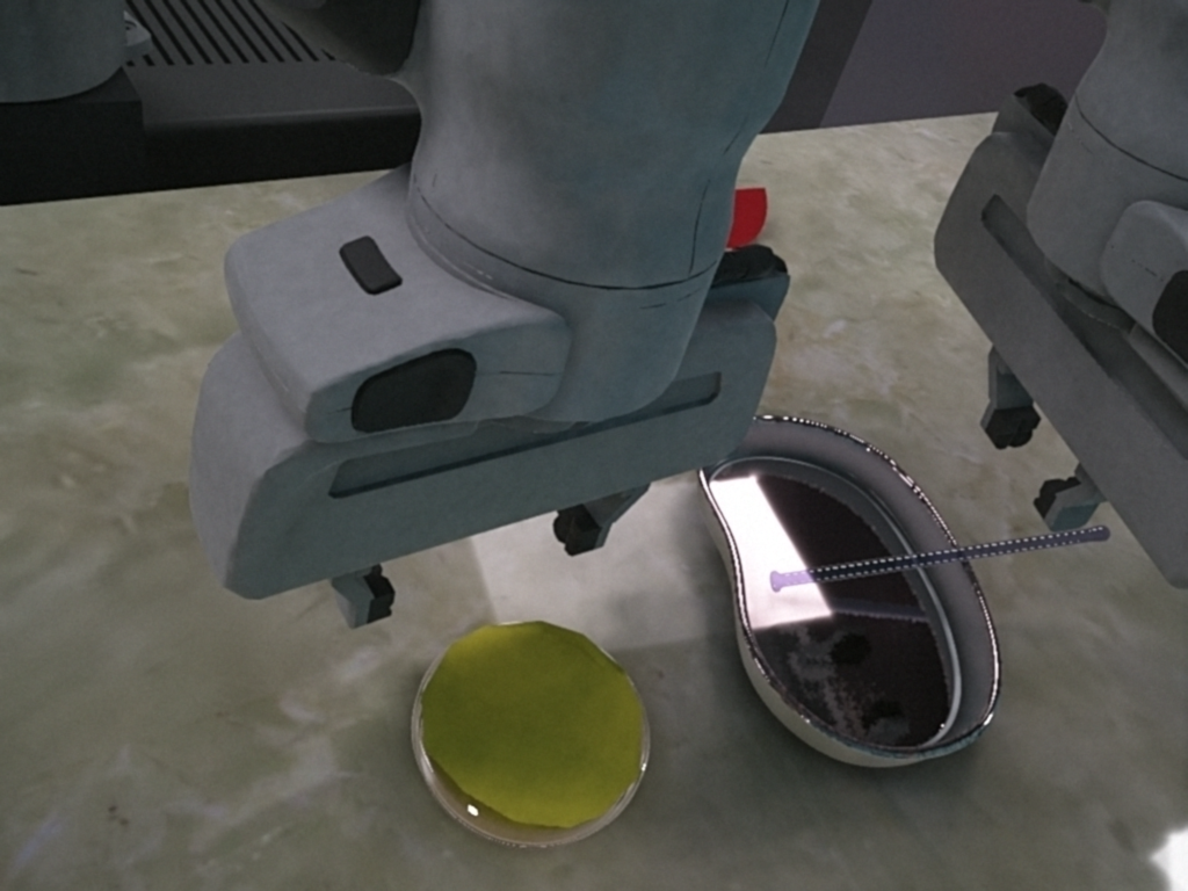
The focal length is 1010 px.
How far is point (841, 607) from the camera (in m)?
0.47
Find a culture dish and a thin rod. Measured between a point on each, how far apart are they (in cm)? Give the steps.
Culture dish: at (509, 772), depth ≈ 35.2 cm
Thin rod: at (1072, 537), depth ≈ 48.6 cm
Offset in the image plane ≈ 26.8 cm
Depth offset = 48.6 − 35.2 = 13.4 cm
Total distance = √(offset in the image plane² + depth offset²) = √(26.8² + 13.4²) = 30.0 cm
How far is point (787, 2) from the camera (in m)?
0.21
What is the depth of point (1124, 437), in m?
0.35
